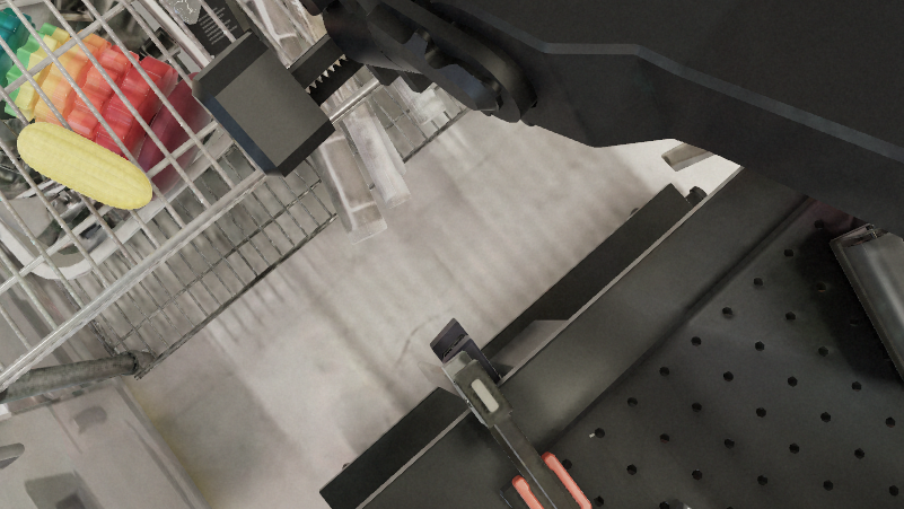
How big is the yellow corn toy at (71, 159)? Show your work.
Actual size ≈ 9.2 cm
Edge pixels: (19, 133), (151, 199)
Size in the image = √((151 − 19)² + (199 − 133)²) = 148 px
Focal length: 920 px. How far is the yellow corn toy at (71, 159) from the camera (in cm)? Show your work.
Depth = focal length × actual size / size in the image = 920 × 9.2 / 148 = 57.2 cm
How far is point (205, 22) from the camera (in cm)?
110.1
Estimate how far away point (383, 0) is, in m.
0.28
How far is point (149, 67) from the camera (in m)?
1.00
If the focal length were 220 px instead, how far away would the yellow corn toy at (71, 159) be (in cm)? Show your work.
Depth = focal length × actual size / size in the image = 220 × 9.2 / 148 = 13.7 cm
